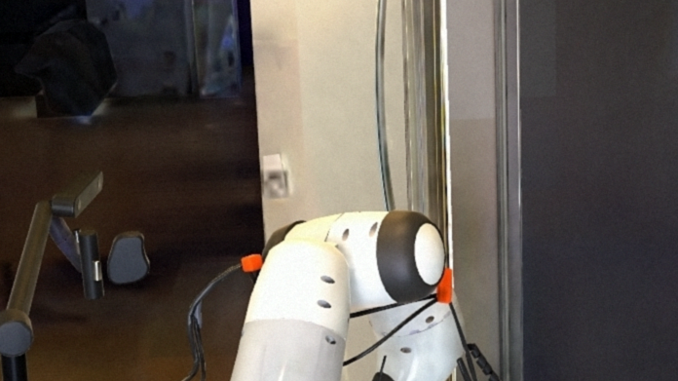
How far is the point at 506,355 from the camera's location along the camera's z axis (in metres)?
1.84

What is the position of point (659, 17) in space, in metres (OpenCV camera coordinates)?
(0.419, -0.227, 1.672)

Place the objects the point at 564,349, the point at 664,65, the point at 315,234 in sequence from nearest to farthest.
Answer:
the point at 315,234 < the point at 664,65 < the point at 564,349

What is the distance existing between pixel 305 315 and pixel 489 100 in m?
0.55

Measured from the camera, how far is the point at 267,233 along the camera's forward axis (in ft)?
10.56

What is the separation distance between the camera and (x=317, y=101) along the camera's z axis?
3.10 m

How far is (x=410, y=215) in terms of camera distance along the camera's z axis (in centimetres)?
139.9

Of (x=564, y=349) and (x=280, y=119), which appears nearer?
(x=564, y=349)

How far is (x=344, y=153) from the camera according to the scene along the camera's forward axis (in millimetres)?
3120

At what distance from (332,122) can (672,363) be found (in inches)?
57.01

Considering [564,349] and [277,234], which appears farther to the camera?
[564,349]

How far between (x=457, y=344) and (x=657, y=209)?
1.265ft

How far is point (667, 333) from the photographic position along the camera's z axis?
1.79m

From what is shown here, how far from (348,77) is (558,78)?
4.602 ft

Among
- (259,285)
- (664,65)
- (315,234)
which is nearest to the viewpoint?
(259,285)

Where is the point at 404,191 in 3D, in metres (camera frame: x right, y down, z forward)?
(0.160, 0.002, 3.116)

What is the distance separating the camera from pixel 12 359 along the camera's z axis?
1406 millimetres

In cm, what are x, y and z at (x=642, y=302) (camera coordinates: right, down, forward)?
(42.2, 15.6, 177.9)

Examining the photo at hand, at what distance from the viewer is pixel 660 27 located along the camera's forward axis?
5.499 feet

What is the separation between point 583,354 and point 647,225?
0.20 meters

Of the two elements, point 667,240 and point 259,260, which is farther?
point 667,240

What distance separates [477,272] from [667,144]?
31.4 centimetres

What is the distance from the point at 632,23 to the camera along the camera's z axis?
5.495 ft
